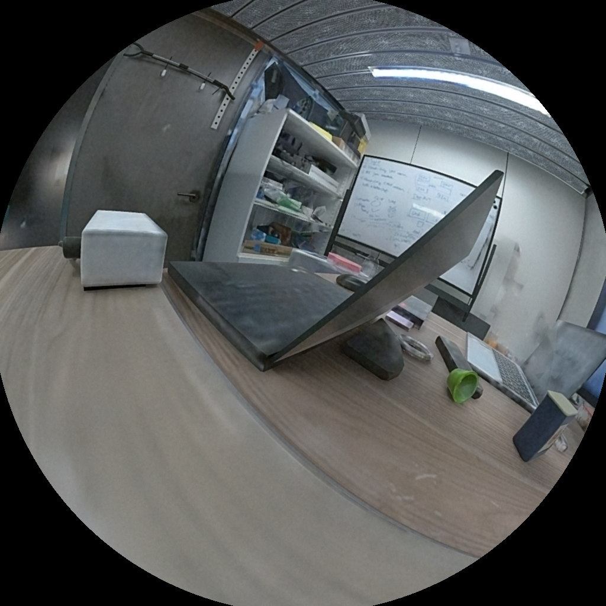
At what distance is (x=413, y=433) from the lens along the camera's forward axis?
14.1cm

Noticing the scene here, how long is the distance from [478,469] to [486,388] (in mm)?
215

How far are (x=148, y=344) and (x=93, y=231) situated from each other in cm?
9.3

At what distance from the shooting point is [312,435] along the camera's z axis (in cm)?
12.1

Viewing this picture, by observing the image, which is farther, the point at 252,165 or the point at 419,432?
the point at 252,165

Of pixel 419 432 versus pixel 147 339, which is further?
pixel 419 432

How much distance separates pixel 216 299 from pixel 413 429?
22.7cm

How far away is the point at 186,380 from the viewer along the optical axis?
0.279ft

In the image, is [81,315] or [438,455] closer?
[81,315]

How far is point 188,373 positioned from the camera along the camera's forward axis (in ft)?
0.29

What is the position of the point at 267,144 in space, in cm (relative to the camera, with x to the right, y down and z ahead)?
(-21.0, -94.7, 102.2)

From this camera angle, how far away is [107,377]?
6.3cm

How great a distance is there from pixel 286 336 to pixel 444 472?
0.18 meters

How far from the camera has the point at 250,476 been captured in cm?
5.6

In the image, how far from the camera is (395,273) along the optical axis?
110mm

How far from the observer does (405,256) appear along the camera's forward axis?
3.88 inches

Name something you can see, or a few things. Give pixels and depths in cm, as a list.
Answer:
- dark angular block (388, 356): 23.3 cm
- grey ring (424, 355): 27.3 cm
- black remote control (446, 352): 30.6 cm
- black laptop (268, 331): 19.0 cm

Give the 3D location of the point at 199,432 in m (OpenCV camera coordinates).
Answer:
(-0.040, 0.050, 0.065)
